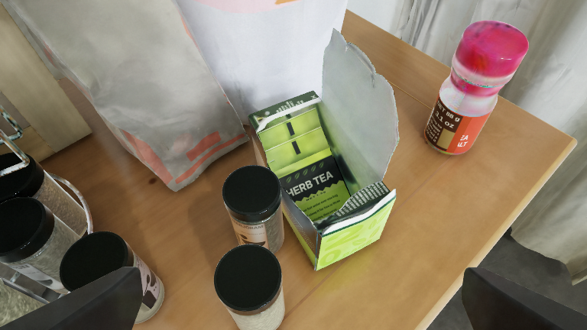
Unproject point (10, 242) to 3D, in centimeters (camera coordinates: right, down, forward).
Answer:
(-18.6, 5.1, 24.6)

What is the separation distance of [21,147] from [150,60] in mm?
206

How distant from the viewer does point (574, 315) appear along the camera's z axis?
0.073 meters

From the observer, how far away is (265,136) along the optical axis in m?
0.351

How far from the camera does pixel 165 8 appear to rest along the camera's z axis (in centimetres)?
26.1

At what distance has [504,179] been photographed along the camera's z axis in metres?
0.391

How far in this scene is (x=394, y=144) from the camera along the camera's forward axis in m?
0.252

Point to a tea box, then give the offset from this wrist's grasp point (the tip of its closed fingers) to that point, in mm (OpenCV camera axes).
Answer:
[364,118], offset (50, -67, 175)

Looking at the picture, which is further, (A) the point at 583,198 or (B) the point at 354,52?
(A) the point at 583,198

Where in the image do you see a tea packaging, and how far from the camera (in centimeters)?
[308,140], 36.1 centimeters

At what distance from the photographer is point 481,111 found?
0.351m

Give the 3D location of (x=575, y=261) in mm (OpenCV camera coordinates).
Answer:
(824, 283, 1094)

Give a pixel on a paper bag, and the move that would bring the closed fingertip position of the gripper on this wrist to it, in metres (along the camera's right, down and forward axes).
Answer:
[169, 69], offset (-0.102, -0.109, 0.199)

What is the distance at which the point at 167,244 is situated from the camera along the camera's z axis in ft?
1.161

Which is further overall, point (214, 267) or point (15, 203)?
point (214, 267)

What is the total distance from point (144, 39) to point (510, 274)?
4.359 ft

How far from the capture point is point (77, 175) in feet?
1.312

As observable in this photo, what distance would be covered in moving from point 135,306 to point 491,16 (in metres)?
0.908

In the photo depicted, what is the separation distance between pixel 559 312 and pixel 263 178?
228 mm

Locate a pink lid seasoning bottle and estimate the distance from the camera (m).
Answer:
(461, 119), 0.362 m

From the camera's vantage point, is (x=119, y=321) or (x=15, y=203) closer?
(x=119, y=321)
